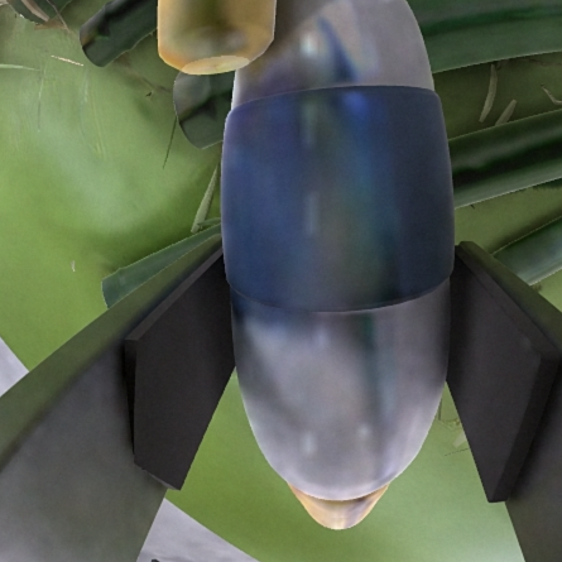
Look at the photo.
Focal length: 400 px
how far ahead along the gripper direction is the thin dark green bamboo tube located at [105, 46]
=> 5.0 centimetres
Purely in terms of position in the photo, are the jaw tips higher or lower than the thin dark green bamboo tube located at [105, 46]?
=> Lower
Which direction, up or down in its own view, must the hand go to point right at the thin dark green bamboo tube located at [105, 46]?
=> Up
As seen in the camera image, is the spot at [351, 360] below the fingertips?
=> Yes
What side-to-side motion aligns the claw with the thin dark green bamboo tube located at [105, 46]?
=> 9.3 centimetres left
